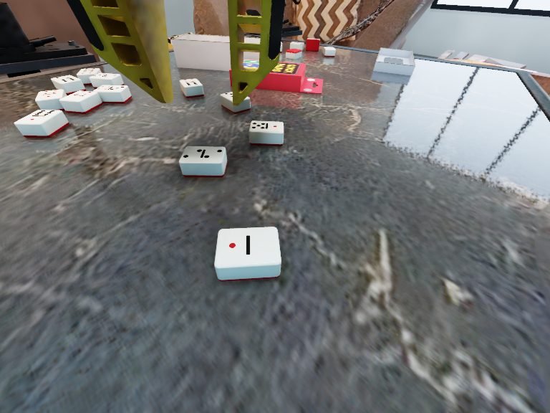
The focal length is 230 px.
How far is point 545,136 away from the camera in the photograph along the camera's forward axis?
23.0cm

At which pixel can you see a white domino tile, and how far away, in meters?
(238, 248), 0.103 meters

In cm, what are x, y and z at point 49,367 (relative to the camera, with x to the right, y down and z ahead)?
(-7.9, 5.6, 8.0)

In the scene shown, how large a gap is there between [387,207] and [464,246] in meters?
0.044

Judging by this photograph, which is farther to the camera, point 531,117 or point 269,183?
point 531,117

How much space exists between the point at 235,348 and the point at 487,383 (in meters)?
0.091

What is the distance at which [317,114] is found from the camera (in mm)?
252

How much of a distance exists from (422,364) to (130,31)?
7.43 inches

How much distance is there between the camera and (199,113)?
244mm

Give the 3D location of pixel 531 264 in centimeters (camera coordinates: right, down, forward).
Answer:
(13.2, 3.0, 11.8)

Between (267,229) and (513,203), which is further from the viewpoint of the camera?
(513,203)

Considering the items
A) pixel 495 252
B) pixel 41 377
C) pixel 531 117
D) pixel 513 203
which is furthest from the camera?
pixel 531 117

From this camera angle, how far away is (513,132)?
0.235 metres

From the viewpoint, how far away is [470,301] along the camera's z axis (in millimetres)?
103

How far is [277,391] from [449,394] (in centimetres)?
5.9

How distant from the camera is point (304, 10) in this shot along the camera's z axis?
115.6cm

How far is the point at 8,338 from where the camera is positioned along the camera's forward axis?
0.284ft

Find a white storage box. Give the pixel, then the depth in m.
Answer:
(195, 49), 0.356 m

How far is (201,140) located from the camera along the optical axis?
0.201 meters
